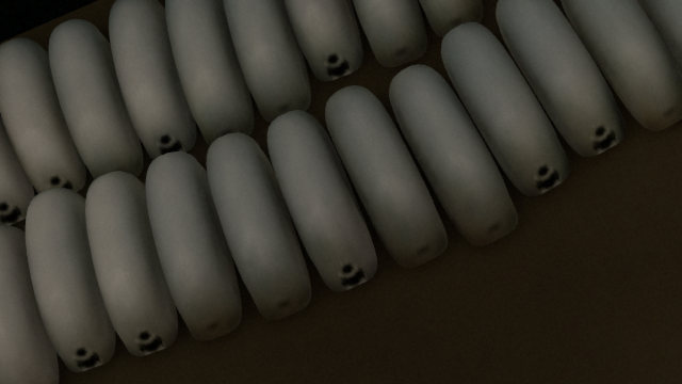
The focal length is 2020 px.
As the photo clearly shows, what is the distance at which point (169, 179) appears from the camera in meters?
0.920

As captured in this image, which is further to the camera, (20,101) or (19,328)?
(20,101)

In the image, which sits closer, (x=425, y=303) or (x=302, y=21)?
(x=425, y=303)

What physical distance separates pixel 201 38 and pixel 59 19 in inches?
4.67

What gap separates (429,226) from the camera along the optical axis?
0.889 metres

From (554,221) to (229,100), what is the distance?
16.9 centimetres

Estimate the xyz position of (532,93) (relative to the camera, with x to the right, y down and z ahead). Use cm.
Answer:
(8.5, -4.4, 89.7)

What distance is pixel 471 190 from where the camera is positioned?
2.881ft

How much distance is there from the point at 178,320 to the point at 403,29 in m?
0.172

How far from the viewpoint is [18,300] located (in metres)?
0.918

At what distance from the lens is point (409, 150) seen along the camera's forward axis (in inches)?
36.75

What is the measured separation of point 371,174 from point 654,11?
146mm

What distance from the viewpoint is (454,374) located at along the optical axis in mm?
866

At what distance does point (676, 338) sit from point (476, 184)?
109 mm

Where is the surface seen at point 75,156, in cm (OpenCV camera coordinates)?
(-12.9, -1.7, 97.6)

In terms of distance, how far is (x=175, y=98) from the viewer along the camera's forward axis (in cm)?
96.2

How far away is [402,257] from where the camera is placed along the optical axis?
895 millimetres

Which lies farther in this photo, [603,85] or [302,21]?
[302,21]

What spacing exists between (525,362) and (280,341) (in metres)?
0.114

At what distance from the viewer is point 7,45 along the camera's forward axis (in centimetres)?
100.1

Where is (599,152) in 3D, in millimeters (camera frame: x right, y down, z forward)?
(115, -18, 898)
